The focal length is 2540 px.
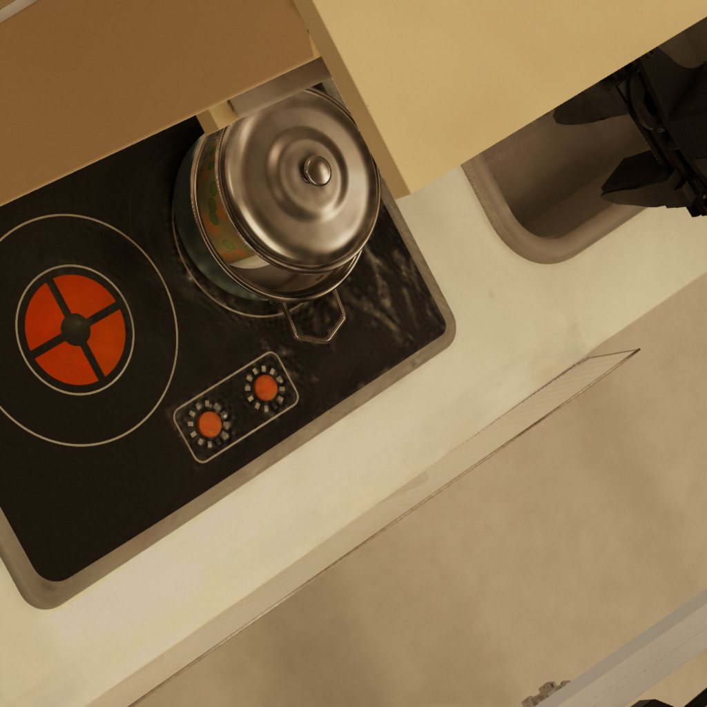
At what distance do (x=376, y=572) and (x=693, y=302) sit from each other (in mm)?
435

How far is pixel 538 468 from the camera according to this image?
2.171m

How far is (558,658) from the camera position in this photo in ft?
7.056

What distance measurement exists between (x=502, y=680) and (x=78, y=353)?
1018 millimetres

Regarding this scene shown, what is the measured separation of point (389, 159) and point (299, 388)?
487 millimetres

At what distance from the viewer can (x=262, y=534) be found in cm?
121.0

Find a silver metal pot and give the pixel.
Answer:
[239, 280]

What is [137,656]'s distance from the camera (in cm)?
116.3

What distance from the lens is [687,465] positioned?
7.425 ft

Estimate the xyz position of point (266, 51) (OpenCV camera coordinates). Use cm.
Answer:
(-2.6, -9.1, 76.9)

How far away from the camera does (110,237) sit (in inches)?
46.64

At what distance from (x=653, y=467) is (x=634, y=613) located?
0.132 m

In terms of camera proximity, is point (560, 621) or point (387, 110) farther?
point (560, 621)

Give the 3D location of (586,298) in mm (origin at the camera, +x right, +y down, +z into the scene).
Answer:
(123, -29, 1343)

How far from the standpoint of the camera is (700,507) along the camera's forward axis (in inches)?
89.12

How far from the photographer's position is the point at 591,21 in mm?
799

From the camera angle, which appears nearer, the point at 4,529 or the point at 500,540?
the point at 4,529

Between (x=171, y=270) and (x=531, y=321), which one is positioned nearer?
(x=171, y=270)
